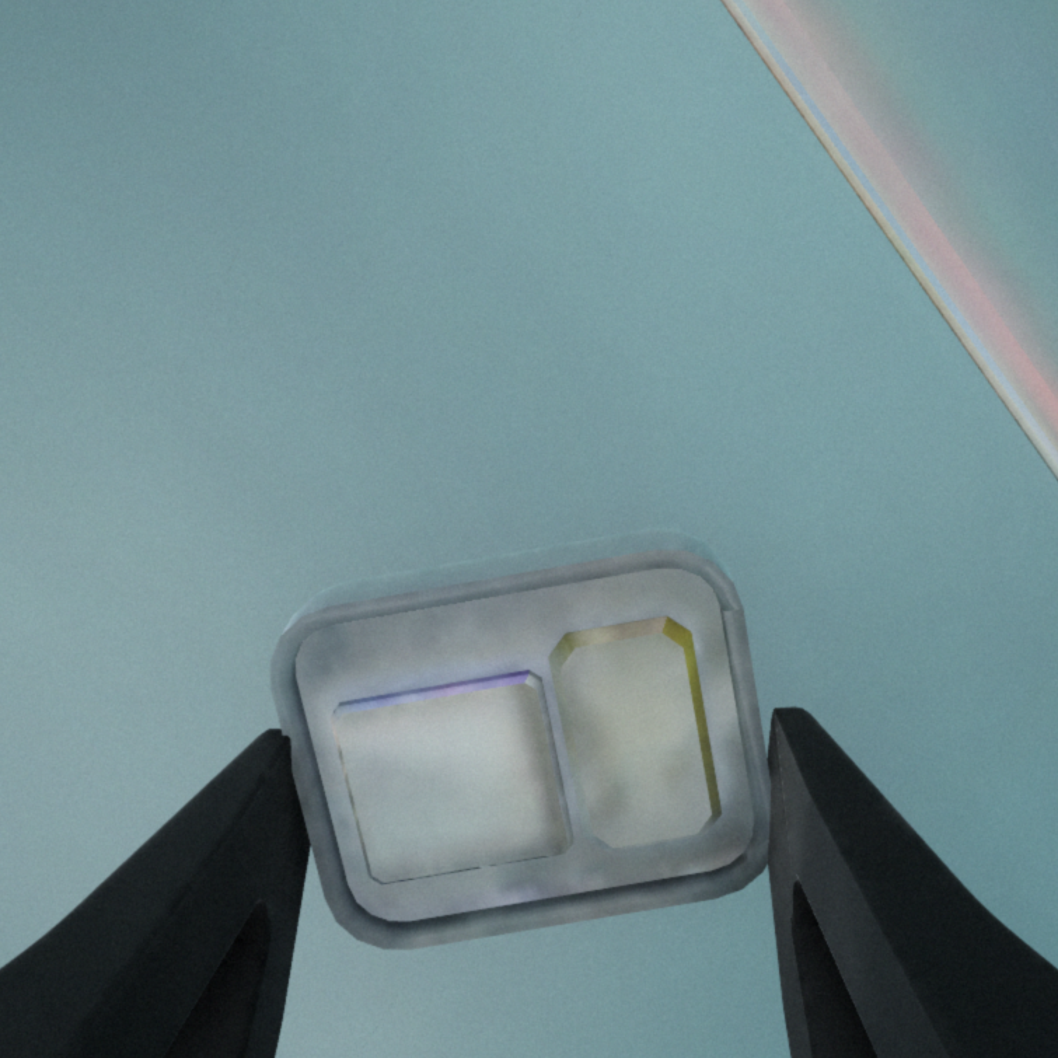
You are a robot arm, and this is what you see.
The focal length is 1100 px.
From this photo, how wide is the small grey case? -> I'd put it at 4.4 cm.
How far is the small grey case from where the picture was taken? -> Roughly 10.3 cm.
